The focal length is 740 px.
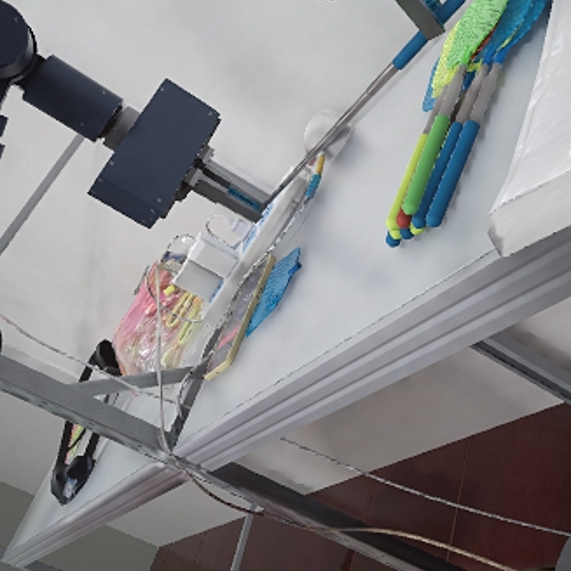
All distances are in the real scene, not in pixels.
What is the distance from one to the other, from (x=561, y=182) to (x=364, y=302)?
0.795 feet

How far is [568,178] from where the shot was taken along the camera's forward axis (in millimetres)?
376

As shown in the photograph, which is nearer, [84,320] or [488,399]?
[488,399]

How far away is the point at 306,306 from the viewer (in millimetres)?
735

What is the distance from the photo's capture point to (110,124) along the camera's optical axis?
2.615 ft

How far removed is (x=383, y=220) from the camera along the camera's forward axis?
2.153 ft

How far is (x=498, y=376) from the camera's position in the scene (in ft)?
4.748

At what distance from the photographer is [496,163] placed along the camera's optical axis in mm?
498

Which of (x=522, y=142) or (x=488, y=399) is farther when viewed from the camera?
(x=488, y=399)

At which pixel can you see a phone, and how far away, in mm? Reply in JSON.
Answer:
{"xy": [236, 318], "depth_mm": 941}

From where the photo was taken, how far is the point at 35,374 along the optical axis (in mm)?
895

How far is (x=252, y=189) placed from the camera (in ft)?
3.684

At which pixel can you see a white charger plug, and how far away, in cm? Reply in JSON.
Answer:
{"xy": [203, 254], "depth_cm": 100.3}

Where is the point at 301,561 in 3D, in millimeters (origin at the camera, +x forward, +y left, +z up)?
(2175, -55, -764)

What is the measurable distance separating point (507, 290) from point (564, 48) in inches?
6.80

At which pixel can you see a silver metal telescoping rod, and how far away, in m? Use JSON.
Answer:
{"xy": [372, 91], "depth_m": 0.656}

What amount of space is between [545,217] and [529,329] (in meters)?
0.964

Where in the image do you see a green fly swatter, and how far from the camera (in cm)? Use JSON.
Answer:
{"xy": [468, 37], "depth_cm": 62.4}

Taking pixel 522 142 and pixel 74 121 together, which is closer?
pixel 522 142

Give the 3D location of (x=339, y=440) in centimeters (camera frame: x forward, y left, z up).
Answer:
(195.0, -14.6, -39.4)

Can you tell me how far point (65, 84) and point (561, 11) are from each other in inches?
19.73
